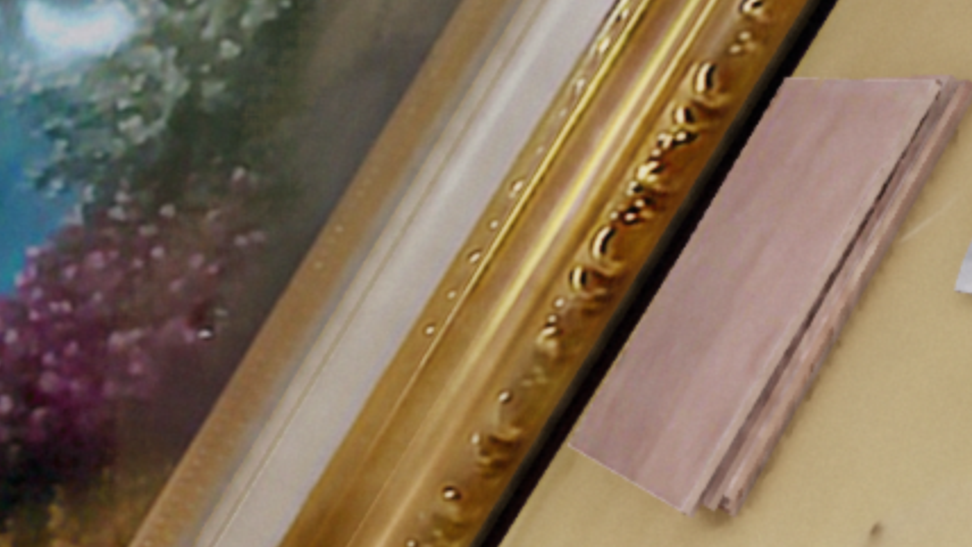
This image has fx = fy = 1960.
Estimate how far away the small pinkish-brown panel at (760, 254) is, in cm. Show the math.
Real size ≈ 17.6 cm
Edge pixels: (628, 480), (864, 79)
Size in the image = √((864 - 628)² + (480 - 79)²) = 465 px
Distance = focal length × real size / size in the image = 1960 × 17.6 / 465 = 74.2 cm
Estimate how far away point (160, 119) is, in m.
0.81
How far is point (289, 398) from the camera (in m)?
0.85
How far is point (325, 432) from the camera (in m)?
0.86
